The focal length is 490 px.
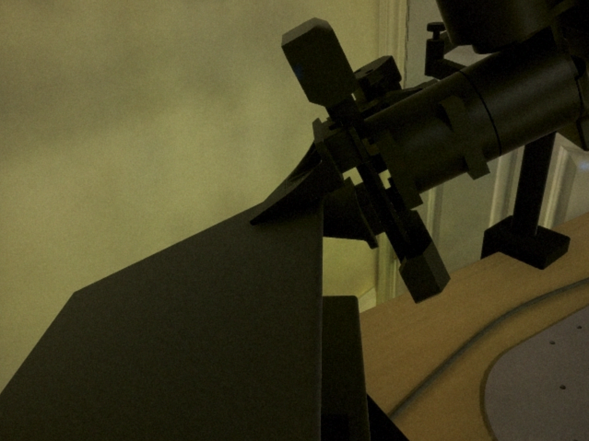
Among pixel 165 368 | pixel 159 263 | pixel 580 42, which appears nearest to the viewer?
pixel 165 368

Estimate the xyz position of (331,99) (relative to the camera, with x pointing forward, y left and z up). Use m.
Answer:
(0.261, -0.020, 0.064)

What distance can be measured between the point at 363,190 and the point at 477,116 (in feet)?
0.273

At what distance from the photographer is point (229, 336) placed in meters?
0.230

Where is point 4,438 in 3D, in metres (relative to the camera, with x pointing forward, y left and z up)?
(0.260, 0.153, -0.115)

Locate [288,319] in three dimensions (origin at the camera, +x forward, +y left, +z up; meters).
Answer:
(0.217, 0.003, -0.044)

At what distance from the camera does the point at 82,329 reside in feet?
1.075

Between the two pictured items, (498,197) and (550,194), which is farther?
(498,197)

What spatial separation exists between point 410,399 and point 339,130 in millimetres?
253

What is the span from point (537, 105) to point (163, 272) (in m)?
0.251

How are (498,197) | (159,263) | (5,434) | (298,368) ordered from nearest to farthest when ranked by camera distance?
(298,368)
(5,434)
(159,263)
(498,197)

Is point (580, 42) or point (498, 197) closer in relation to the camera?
point (580, 42)

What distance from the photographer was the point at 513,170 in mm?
1321

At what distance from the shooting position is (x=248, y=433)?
17.3cm

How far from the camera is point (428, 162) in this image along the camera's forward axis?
0.280 meters

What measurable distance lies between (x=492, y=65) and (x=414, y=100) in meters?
0.046

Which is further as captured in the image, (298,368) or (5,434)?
(5,434)

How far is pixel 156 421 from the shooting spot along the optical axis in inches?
8.09

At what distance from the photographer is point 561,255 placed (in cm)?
58.7

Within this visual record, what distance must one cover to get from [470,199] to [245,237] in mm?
1263

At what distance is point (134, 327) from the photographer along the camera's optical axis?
0.290 m

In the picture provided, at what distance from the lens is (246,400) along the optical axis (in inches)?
7.39
